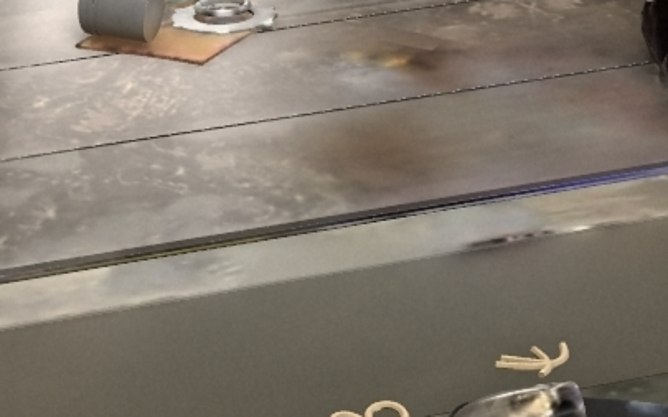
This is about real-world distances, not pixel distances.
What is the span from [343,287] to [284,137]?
0.242 metres

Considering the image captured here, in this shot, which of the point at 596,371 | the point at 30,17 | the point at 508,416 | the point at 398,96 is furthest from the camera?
the point at 30,17

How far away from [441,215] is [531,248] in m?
0.089

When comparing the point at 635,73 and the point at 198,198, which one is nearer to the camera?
the point at 198,198

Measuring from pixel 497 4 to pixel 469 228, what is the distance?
18.44 inches

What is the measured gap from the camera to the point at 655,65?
2.167m

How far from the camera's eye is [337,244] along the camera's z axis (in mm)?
1878

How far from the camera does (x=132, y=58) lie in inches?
86.51

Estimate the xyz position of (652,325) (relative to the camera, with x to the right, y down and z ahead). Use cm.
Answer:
(29.0, 10.7, 196.7)

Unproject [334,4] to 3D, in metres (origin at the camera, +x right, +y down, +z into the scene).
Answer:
(0.000, -0.218, 2.305)

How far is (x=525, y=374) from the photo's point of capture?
6.409 ft

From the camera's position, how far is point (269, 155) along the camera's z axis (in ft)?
6.608

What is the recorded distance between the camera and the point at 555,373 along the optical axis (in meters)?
1.962

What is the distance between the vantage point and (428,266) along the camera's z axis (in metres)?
1.865

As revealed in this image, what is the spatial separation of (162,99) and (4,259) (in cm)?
32.0

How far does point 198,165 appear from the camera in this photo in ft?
6.560

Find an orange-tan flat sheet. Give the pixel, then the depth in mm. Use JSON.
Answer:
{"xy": [183, 42], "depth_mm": 2219}

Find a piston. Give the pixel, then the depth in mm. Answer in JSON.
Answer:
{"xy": [131, 9], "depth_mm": 2174}

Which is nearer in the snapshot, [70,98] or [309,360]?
[309,360]
